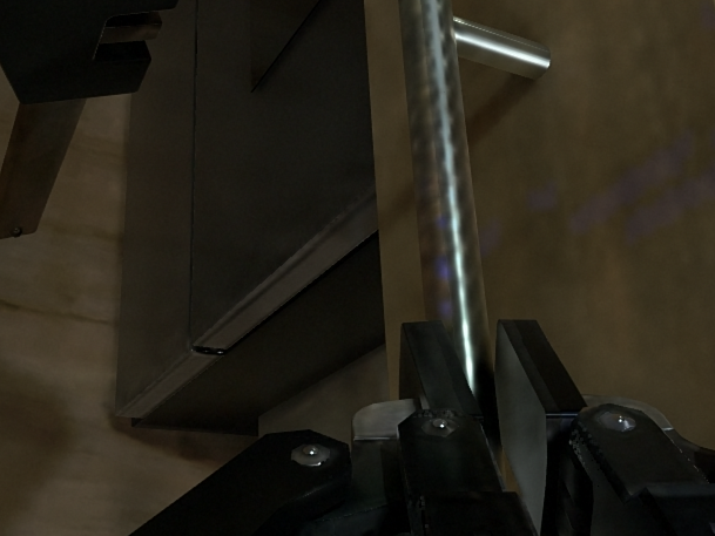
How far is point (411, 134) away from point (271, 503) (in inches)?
4.11

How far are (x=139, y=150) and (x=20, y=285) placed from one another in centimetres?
18.4

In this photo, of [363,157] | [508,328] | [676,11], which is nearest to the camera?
[508,328]

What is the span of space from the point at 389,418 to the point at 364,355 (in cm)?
59.2

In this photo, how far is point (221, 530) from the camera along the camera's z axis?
104 millimetres

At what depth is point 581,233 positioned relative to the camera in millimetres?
200

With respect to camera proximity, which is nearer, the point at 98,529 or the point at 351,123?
the point at 351,123

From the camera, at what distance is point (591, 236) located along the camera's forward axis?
0.197m

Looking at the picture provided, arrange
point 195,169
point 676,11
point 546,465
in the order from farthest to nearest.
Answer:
point 195,169 > point 676,11 > point 546,465

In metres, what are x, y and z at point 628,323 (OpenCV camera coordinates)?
(0.053, 0.011, 0.184)

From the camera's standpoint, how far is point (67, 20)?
0.209 m

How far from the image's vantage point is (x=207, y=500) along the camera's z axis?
11.0 cm

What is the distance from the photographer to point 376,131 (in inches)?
11.46

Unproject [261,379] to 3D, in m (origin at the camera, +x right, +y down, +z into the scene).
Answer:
(-0.083, 0.096, 0.791)

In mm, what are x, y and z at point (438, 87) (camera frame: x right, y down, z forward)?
(17, -38, 194)

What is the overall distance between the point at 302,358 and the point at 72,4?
553mm

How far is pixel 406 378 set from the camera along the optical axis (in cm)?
16.4

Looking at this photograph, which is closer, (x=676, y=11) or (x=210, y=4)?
(x=676, y=11)

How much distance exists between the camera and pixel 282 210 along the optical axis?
1.880 ft

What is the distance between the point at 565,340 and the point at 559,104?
5.5cm

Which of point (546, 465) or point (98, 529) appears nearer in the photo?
point (546, 465)

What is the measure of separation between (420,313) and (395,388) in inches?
0.91

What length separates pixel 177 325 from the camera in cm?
74.1
